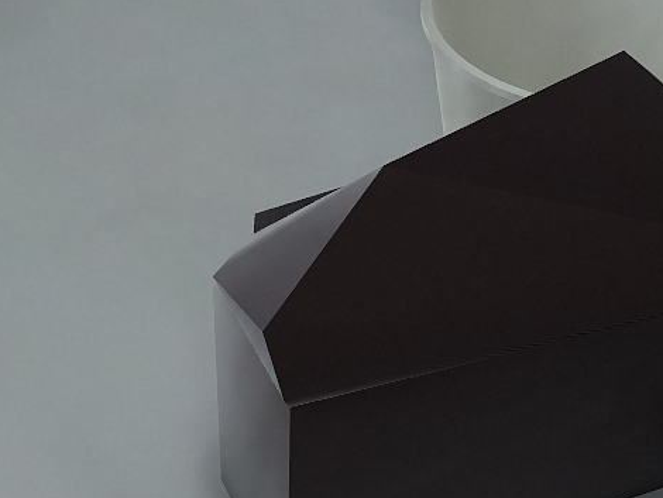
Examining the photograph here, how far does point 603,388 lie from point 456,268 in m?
0.059

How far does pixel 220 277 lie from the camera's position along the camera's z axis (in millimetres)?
178

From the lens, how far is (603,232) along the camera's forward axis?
0.542ft

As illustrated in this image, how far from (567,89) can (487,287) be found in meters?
0.041

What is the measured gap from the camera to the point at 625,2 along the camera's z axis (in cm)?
31.5

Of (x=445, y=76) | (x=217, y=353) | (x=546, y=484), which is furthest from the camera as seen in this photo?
(x=445, y=76)

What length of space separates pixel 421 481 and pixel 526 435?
25 mm

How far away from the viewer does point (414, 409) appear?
177 mm

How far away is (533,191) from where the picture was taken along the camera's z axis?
0.159 meters

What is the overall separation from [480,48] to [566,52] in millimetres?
33

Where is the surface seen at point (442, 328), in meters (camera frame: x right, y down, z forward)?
(0.019, 0.013, 0.157)

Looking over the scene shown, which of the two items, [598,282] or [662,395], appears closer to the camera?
[598,282]

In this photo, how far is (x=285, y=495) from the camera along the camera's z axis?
0.190m

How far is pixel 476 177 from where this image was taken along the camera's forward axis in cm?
15.5

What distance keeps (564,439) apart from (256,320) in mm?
91

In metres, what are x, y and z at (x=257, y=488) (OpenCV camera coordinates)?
(-0.017, 0.055, 0.214)

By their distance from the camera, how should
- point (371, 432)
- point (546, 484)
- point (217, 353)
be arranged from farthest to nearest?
point (546, 484), point (217, 353), point (371, 432)

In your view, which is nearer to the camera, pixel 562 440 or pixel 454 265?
pixel 454 265

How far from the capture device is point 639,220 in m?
0.167

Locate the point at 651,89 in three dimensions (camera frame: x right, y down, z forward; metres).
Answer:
(0.062, -0.031, 0.177)

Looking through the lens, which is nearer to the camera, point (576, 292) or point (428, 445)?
point (576, 292)

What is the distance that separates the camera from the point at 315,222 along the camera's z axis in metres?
0.157

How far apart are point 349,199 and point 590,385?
0.074 m
